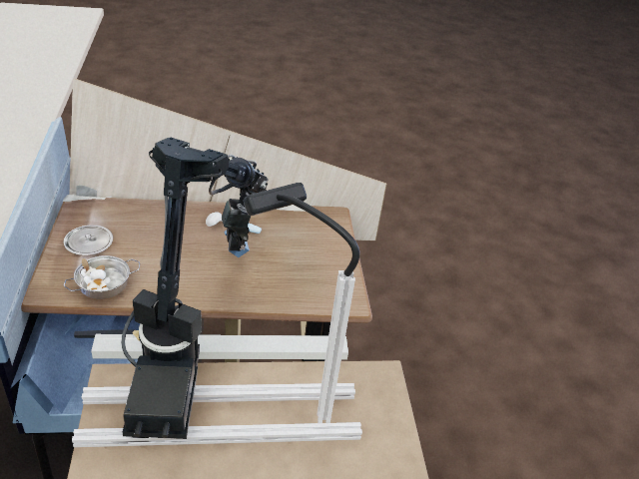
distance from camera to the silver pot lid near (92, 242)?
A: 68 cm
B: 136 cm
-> B
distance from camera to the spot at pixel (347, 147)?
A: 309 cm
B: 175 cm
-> A
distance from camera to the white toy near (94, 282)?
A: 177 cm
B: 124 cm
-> B
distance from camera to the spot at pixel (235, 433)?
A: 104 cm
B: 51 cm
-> A
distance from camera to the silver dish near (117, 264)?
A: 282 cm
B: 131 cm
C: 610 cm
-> B
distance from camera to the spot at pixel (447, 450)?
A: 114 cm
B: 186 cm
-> B
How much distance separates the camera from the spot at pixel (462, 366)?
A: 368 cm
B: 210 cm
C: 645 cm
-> B
